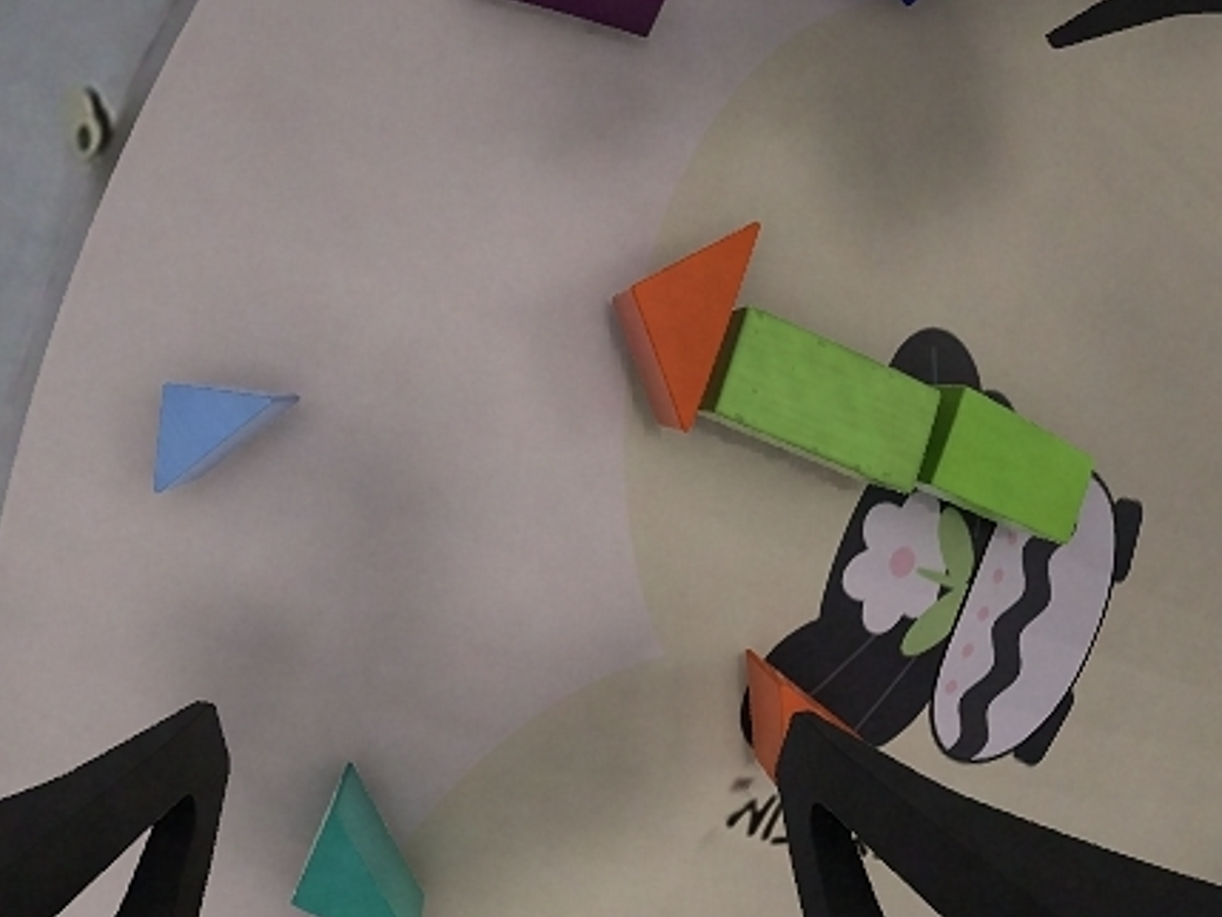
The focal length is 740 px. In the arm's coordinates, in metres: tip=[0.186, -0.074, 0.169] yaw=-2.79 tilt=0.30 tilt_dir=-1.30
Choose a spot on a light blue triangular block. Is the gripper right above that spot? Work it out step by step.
Light blue triangular block: pixel (197, 411)
Spot straight below the gripper: (495, 585)
Gap right in the image ≈ -0.071 m
Gap up in the image ≈ 0.046 m
Image right, in the arm's axes = (cos(yaw), sin(yaw)) = (cos(-2.79), sin(-2.79)) = (-0.939, -0.344)
Image up, in the arm's axes = (-sin(yaw), cos(yaw)) = (0.344, -0.939)
Move = gap right × image right + gap up × image up = -0.071 × (-0.939, -0.344) + 0.046 × (0.344, -0.939) = (0.082, -0.019) m
Target = tip + move = (0.186, -0.074) + (0.082, -0.019) = (0.268, -0.093) m
Length of the move = √(0.082² + (-0.019)²) = 0.084 m
Lined up (within 0.02 m)? 0.084 ≥ 0.02, so no
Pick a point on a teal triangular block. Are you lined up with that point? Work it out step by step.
Teal triangular block: pixel (348, 887)
Spot straight below the gripper: (495, 585)
Gap right in the image ≈ -0.039 m
Gap up in the image ≈ -0.081 m
Image right, in the arm's axes = (cos(yaw), sin(yaw)) = (cos(-2.79), sin(-2.79)) = (-0.939, -0.344)
Image up, in the arm's axes = (-sin(yaw), cos(yaw)) = (0.344, -0.939)
Move = gap right × image right + gap up × image up = -0.039 × (-0.939, -0.344) + (-0.081) × (0.344, -0.939) = (0.009, 0.089) m
Target = tip + move = (0.186, -0.074) + (0.009, 0.089) = (0.195, 0.015) m
Length of the move = √(0.009² + 0.089²) = 0.089 m
Lined up (within 0.02 m)? 0.089 ≥ 0.02, so no
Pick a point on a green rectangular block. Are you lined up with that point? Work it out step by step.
Green rectangular block: pixel (1012, 474)
Spot straight below the gripper: (495, 585)
Gap right in the image ≈ 0.141 m
Gap up in the image ≈ 0.032 m
Image right, in the arm's axes = (cos(yaw), sin(yaw)) = (cos(-2.79), sin(-2.79)) = (-0.939, -0.344)
Image up, in the arm's axes = (-sin(yaw), cos(yaw)) = (0.344, -0.939)
Move = gap right × image right + gap up × image up = 0.141 × (-0.939, -0.344) + 0.032 × (0.344, -0.939) = (-0.121, -0.079) m
Target = tip + move = (0.186, -0.074) + (-0.121, -0.079) = (0.065, -0.153) m
Length of the move = √((-0.121)² + (-0.079)²) = 0.145 m
Lined up (within 0.02 m)? 0.145 ≥ 0.02, so no
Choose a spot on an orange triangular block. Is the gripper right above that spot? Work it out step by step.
Orange triangular block: pixel (699, 289)
Spot straight below the gripper: (495, 585)
Gap right in the image ≈ 0.045 m
Gap up in the image ≈ 0.077 m
Image right, in the arm's axes = (cos(yaw), sin(yaw)) = (cos(-2.79), sin(-2.79)) = (-0.939, -0.344)
Image up, in the arm's axes = (-sin(yaw), cos(yaw)) = (0.344, -0.939)
Move = gap right × image right + gap up × image up = 0.045 × (-0.939, -0.344) + 0.077 × (0.344, -0.939) = (-0.016, -0.088) m
Target = tip + move = (0.186, -0.074) + (-0.016, -0.088) = (0.170, -0.162) m
Length of the move = √((-0.016)² + (-0.088)²) = 0.089 m
Lined up (within 0.02 m)? 0.089 ≥ 0.02, so no
